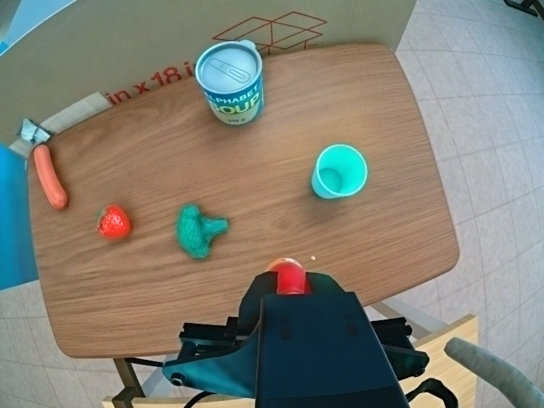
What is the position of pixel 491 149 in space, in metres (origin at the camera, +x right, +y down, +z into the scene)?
(1.147, -0.287, 1.031)

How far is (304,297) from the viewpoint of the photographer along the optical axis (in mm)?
69

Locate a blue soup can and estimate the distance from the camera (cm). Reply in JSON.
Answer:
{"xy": [252, 103], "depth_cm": 26.5}

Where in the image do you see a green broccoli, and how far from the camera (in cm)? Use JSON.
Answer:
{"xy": [195, 231], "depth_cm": 26.5}

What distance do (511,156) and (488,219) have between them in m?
0.436

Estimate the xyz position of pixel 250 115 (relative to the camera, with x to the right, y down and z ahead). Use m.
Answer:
(-0.024, -0.100, 0.287)

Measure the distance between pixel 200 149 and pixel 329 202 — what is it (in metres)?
0.163

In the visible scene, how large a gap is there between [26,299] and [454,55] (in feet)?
9.052

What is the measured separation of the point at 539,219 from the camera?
991mm

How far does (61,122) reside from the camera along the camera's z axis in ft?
0.973

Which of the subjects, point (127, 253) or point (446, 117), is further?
point (446, 117)

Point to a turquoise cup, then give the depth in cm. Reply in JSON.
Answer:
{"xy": [344, 180], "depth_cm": 28.7}

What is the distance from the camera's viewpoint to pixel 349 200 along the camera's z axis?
295 mm

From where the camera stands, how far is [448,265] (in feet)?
0.939

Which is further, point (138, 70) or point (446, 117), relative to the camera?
point (446, 117)

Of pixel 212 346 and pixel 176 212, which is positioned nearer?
pixel 212 346

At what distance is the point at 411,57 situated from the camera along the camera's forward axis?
107.9 cm

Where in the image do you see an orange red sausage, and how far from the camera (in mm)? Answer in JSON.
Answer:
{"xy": [52, 191], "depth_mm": 269}

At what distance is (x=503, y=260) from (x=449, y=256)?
3.930 feet

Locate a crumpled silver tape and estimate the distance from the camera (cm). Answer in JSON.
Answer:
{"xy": [25, 132], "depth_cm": 26.9}

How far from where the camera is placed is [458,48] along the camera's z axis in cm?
109.8

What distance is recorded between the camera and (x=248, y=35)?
0.281 metres

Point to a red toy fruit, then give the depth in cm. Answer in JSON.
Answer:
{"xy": [110, 220], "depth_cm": 25.4}
